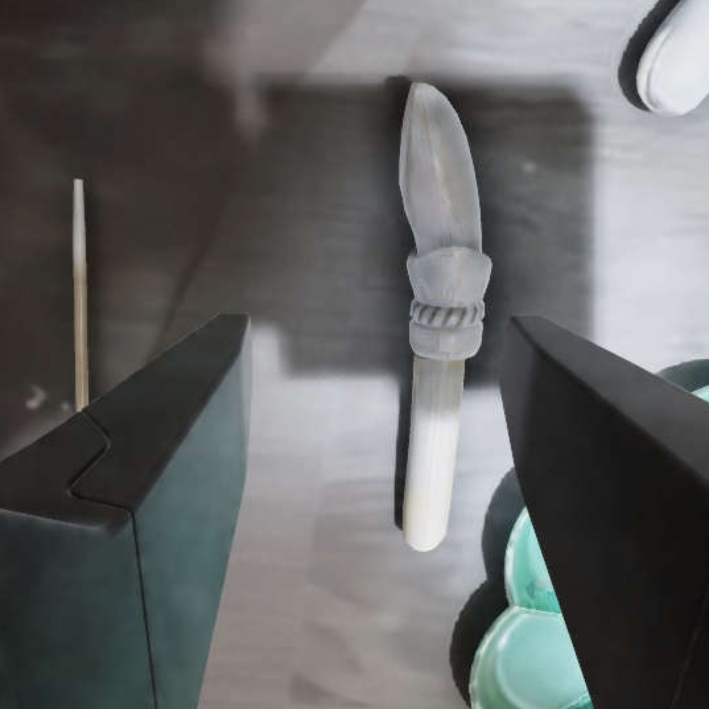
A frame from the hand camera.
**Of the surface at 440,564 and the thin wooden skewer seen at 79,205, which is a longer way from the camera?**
The surface at 440,564

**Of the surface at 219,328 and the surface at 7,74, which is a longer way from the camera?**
The surface at 7,74

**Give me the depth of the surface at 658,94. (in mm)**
173mm

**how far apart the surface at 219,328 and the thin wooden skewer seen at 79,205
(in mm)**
93mm

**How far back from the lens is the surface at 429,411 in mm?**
181mm

